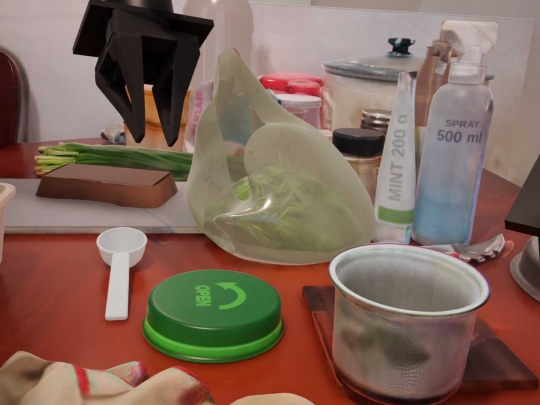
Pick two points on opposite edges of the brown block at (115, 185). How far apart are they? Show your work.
True size ≈ 16.8 cm
Opposite edges: (40, 179), (177, 191)
Size in the image = √((177 - 40)² + (191 - 179)²) = 138 px
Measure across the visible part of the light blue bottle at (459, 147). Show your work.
True size ≈ 6.5 cm
Opposite edges: (424, 141), (485, 152)
Size in the image = √((485 - 424)² + (152 - 141)²) = 62 px
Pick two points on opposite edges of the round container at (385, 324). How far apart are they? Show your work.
True size ≈ 8.4 cm
Opposite edges: (333, 324), (474, 324)
Size in the image = 474 - 333 = 141 px
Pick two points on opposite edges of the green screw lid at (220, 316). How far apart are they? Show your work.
True size ≈ 10.0 cm
Opposite edges: (144, 316), (281, 316)
Size in the image = 281 - 144 = 137 px
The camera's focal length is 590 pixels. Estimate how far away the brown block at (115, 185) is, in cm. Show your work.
Depth = focal length · true size / size in the image = 590 · 16.8 / 138 = 71.8 cm
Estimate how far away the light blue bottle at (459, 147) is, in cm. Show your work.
Depth = focal length · true size / size in the image = 590 · 6.5 / 62 = 61.9 cm
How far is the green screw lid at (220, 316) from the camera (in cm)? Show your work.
Depth = focal length · true size / size in the image = 590 · 10.0 / 137 = 43.1 cm
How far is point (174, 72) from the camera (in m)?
0.472
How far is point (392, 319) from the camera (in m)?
0.334
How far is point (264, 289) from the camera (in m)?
0.467
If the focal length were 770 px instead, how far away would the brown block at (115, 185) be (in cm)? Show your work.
Depth = focal length · true size / size in the image = 770 · 16.8 / 138 = 93.7 cm
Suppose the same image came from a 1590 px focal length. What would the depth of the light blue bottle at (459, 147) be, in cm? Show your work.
Depth = focal length · true size / size in the image = 1590 · 6.5 / 62 = 166.7 cm
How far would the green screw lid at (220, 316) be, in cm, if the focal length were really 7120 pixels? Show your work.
Depth = focal length · true size / size in the image = 7120 · 10.0 / 137 = 519.7 cm
